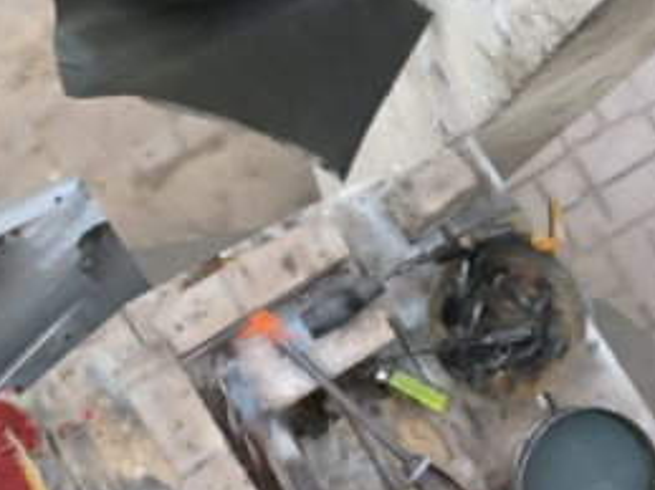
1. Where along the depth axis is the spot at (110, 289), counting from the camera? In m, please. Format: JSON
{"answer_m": 1.69}
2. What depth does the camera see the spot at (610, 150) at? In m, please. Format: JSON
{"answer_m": 2.70}
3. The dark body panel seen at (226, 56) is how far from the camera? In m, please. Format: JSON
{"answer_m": 1.25}
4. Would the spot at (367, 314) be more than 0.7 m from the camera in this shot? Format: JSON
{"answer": true}
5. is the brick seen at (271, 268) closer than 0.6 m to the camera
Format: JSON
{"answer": false}
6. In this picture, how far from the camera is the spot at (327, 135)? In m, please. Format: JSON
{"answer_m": 1.34}
